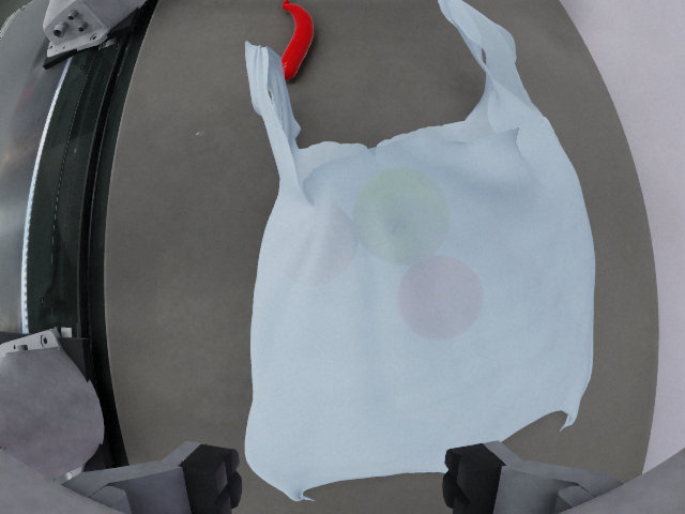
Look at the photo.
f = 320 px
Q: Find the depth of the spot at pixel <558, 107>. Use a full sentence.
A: Along the camera's viewing axis, the spot at pixel <558, 107> is 13.1 in out.
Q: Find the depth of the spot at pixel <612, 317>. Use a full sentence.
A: Along the camera's viewing axis, the spot at pixel <612, 317> is 11.7 in out.
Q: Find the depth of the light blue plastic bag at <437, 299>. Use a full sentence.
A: Along the camera's viewing axis, the light blue plastic bag at <437, 299> is 6.8 in out.
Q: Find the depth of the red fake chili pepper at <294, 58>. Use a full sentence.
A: Along the camera's viewing axis, the red fake chili pepper at <294, 58> is 12.1 in out.
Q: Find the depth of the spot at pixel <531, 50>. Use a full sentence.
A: Along the camera's viewing axis, the spot at pixel <531, 50> is 13.6 in out.
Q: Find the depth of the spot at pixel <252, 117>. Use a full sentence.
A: Along the camera's viewing axis, the spot at pixel <252, 117> is 12.5 in out.
